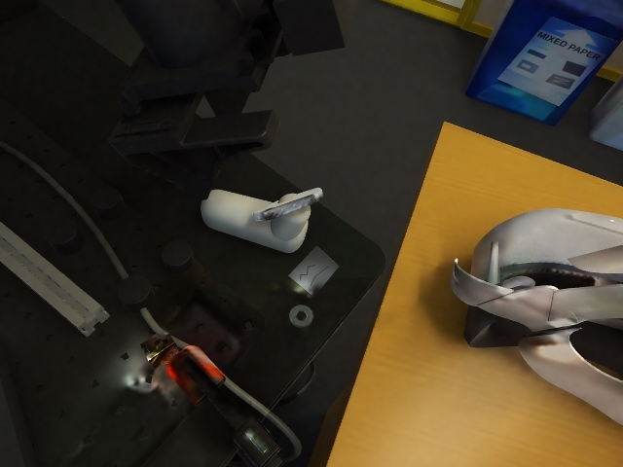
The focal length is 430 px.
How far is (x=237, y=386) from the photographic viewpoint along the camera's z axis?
30.9 cm

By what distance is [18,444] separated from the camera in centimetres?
26.2

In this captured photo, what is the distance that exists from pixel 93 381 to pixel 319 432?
103.2 cm

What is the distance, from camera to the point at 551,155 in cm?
190.6

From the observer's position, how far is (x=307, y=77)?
1992mm

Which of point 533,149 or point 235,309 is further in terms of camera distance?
point 533,149

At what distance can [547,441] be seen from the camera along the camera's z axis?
330mm

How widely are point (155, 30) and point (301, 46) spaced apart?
3.24 inches

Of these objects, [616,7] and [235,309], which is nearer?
[235,309]

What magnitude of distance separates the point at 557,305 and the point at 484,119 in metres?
1.925

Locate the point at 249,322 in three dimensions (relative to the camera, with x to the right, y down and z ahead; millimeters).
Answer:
(-49, 70, 341)

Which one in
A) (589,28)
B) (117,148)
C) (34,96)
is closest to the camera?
(117,148)

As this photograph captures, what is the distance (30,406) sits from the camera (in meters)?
0.292

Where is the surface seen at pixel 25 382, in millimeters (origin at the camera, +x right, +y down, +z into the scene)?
(-197, 103, 299)

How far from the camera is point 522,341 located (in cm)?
30.9

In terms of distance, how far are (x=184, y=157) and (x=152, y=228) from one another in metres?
0.118

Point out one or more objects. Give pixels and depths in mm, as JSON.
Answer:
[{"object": "handheld controller", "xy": [264, 218], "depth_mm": 332}, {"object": "washer", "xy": [302, 309], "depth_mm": 357}, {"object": "headset", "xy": [558, 320], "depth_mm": 271}]

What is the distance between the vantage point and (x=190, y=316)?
1.100 feet
